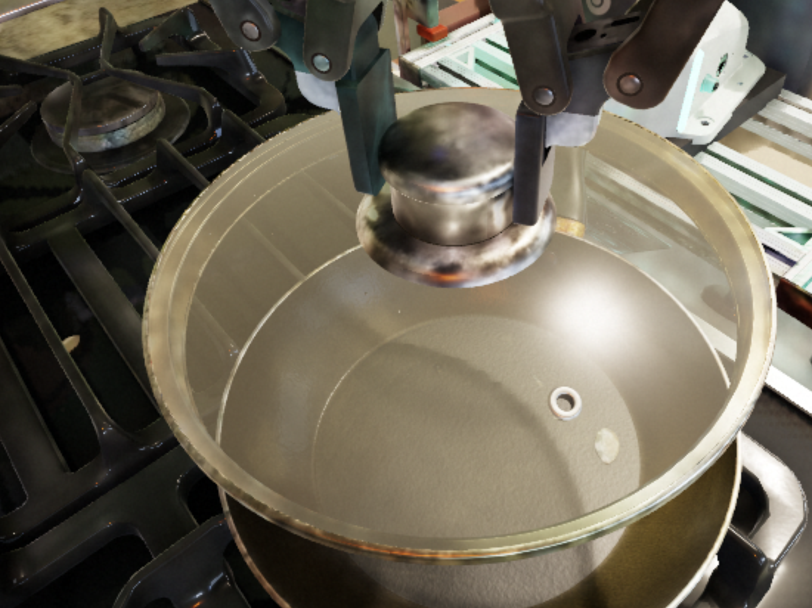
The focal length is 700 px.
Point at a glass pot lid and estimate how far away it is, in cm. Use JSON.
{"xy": [442, 347], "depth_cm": 18.0}
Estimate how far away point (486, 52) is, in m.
0.79
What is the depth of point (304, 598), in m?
0.23
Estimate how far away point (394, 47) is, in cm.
140.9
